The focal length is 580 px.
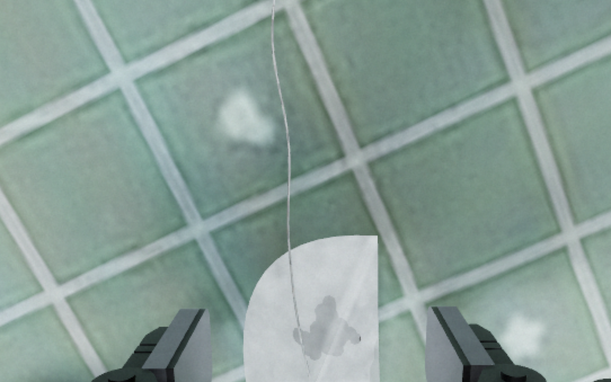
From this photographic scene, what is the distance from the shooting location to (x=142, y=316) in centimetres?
17.6

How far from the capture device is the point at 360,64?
0.535ft

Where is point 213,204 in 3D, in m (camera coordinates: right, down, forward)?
(-0.026, 0.004, 0.170)

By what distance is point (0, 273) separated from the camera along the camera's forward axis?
0.575 feet

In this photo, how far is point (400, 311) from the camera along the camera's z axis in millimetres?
174

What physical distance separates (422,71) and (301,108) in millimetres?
35

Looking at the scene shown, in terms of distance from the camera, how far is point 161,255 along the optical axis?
0.568 ft

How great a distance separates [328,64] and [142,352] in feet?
0.292

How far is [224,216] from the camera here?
171 millimetres

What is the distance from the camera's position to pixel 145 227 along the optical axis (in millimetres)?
172

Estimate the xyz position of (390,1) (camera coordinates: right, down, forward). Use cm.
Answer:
(2.3, -5.0, 16.0)

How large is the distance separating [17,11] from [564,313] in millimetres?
177

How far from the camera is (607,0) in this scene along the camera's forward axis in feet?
0.521

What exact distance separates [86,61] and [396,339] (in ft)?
0.392

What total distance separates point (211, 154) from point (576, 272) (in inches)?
4.45

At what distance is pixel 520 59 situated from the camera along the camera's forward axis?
16.2cm

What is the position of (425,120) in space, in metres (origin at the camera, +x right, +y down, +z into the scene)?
(0.034, -0.020, 0.165)
